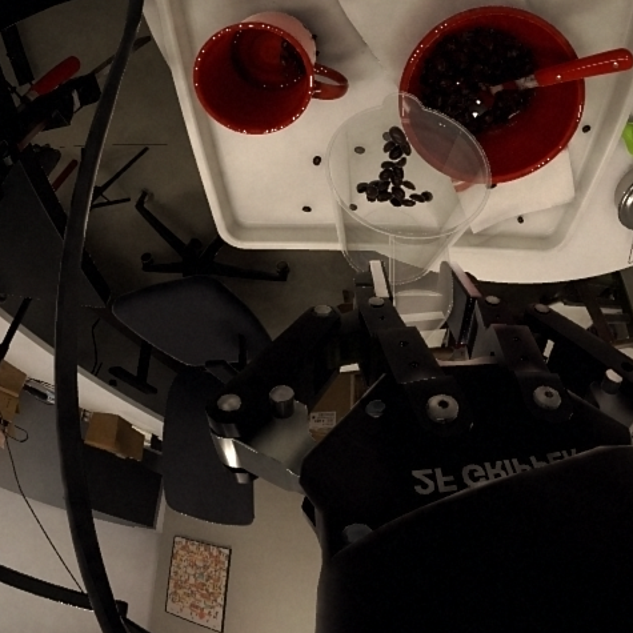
Operator: Which one is closer up, the red handled spoon located at column 584, row 68 or the office chair located at column 183, row 316?
Robot: The red handled spoon
Operator: How far is the surface at column 200, row 399 located from the surface at column 187, row 115?
Robot: About 49.4 inches
Operator: Find out if the clear container located at column 428, row 275 is farther than 7.9 inches from the camera
Robot: No
